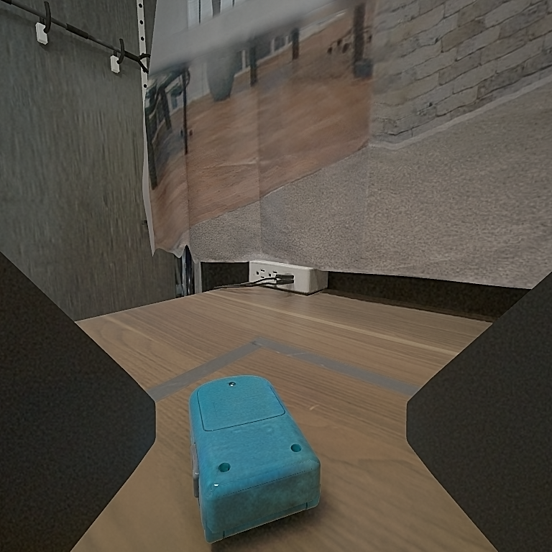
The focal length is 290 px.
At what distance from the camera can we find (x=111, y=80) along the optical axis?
4.513ft

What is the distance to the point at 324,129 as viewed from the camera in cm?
46.7

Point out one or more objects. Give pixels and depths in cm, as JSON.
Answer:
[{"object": "turquoise handheld gadget", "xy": [233, 485], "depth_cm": 10.9}]

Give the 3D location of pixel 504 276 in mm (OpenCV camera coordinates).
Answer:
(274, 0, 350)

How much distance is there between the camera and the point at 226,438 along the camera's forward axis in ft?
0.430

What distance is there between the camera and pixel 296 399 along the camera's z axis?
0.704 feet

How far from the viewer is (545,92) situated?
31.4 centimetres

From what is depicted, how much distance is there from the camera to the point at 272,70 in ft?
1.668

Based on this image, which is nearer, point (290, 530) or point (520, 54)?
point (290, 530)

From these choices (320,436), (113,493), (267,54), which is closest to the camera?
(113,493)

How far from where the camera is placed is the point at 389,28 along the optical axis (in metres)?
0.396

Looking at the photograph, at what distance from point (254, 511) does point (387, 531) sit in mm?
60

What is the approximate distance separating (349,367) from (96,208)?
1.518 m

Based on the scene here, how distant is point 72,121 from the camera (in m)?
1.280

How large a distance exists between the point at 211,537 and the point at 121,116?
1748mm

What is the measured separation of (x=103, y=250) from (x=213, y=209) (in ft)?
3.588

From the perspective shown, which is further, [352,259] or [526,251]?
[352,259]

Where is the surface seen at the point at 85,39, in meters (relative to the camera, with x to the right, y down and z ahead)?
(-0.834, -1.035, 1.277)
